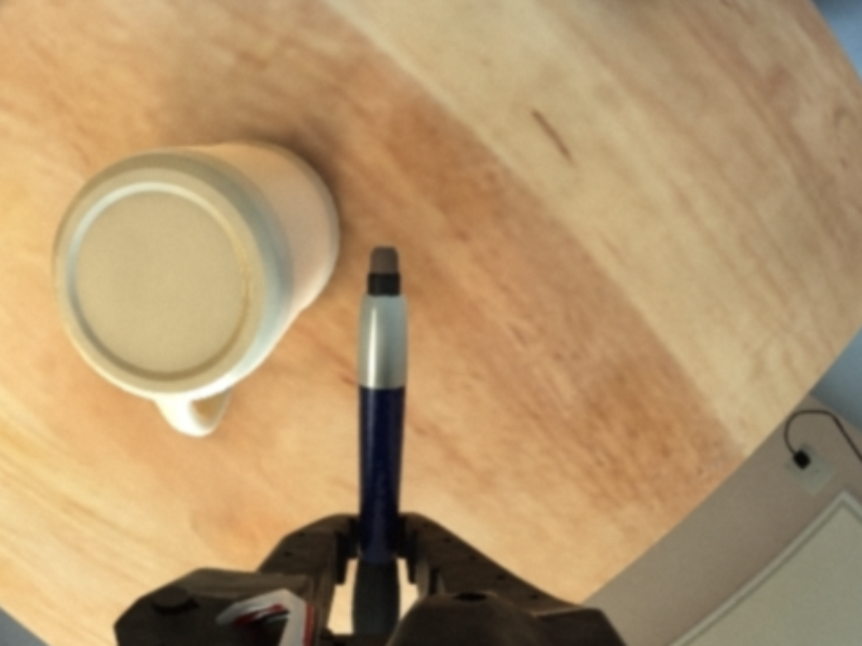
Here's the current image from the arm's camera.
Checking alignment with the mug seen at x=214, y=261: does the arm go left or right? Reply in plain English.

The mug seen at x=214, y=261 lies to the gripper's left.

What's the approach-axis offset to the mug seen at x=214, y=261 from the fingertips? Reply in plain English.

Along the tool axis, the mug seen at x=214, y=261 sits beyond the tool tip by 0.6 centimetres.

